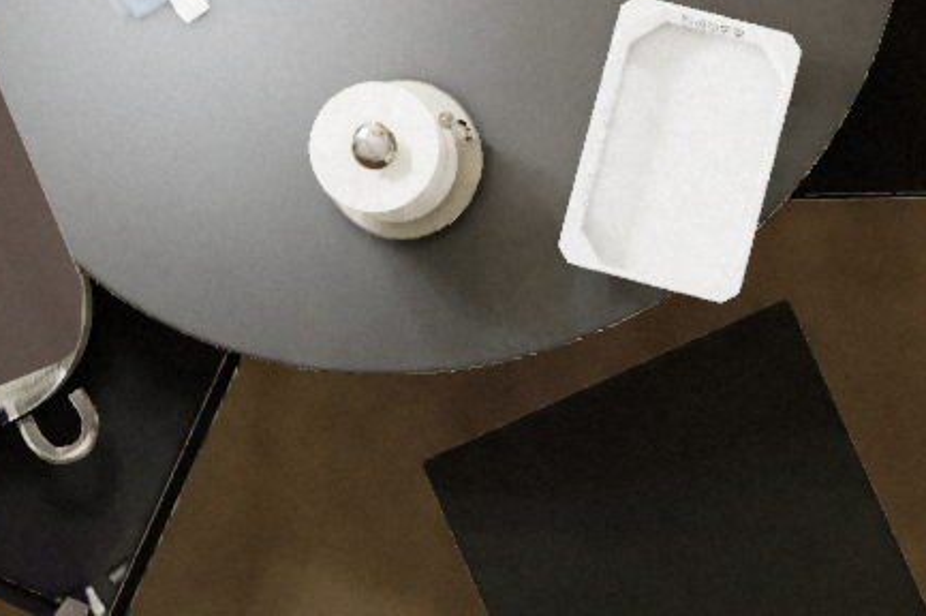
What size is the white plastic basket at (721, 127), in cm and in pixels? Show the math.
True span: about 29.6 cm
Opposite edges: (645, 281), (715, 15)
Span in the image = sqrt((715 - 645)^2 + (281 - 15)^2) = 275 px
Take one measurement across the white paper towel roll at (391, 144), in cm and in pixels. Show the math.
True span: about 13.1 cm
Opposite edges: (336, 200), (429, 106)
Span in the image = sqrt((429 - 336)^2 + (200 - 106)^2) = 132 px
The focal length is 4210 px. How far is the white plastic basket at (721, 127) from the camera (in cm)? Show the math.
Distance from the camera = focal length * true span / span in the image = 4210 * 29.6 / 275 = 453.1 cm
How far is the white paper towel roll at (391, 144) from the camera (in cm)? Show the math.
Distance from the camera = focal length * true span / span in the image = 4210 * 13.1 / 132 = 417.8 cm
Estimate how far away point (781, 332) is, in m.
4.711
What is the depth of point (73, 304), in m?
2.991
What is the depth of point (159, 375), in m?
4.729
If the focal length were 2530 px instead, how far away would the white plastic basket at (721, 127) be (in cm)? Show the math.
Distance from the camera = focal length * true span / span in the image = 2530 * 29.6 / 275 = 272.3 cm
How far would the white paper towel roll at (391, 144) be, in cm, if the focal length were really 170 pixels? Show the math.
Distance from the camera = focal length * true span / span in the image = 170 * 13.1 / 132 = 16.9 cm
